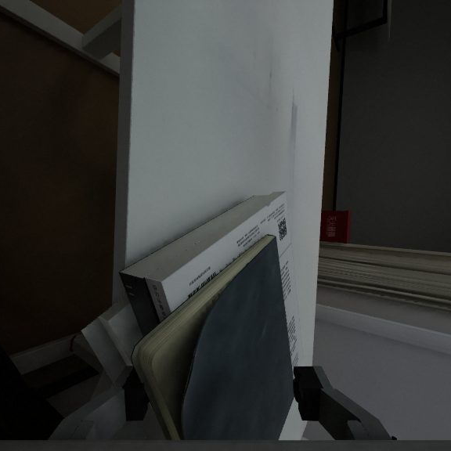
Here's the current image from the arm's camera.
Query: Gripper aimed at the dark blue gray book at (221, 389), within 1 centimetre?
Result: no
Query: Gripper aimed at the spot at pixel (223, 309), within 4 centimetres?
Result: yes
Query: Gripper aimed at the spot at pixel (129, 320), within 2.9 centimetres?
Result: no
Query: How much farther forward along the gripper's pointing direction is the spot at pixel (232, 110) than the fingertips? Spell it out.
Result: fifteen centimetres
